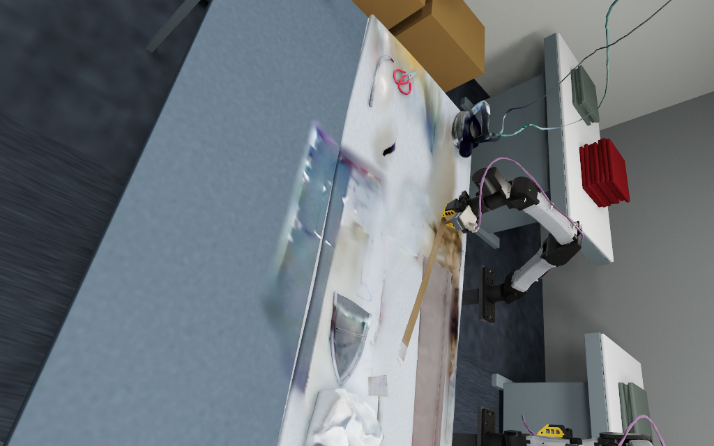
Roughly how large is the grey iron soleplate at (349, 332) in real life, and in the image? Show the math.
Actual size ~ 20.6 cm
Opposite edges: (345, 382), (352, 301)
Size in the image = sqrt((352 - 345)**2 + (382 - 301)**2) = 81 px
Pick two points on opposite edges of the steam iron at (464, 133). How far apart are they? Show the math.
Actual size ~ 15.6 cm
Opposite edges: (451, 140), (489, 121)
Size in the image = sqrt((489 - 451)**2 + (140 - 121)**2) = 42 px
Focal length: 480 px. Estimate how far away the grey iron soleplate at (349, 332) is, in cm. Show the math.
Distance from the camera = focal length * actual size / size in the image = 480 * 20.6 / 81 = 122.1 cm
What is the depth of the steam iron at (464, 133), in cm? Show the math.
Distance from the camera = focal length * actual size / size in the image = 480 * 15.6 / 42 = 178.3 cm
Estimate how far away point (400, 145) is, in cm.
160.1
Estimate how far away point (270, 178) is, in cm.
117.0
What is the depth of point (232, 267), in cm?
103.5
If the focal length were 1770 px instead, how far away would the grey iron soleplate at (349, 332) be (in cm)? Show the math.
Distance from the camera = focal length * actual size / size in the image = 1770 * 20.6 / 81 = 450.1 cm
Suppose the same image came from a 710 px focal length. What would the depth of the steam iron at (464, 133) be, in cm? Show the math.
Distance from the camera = focal length * actual size / size in the image = 710 * 15.6 / 42 = 263.7 cm
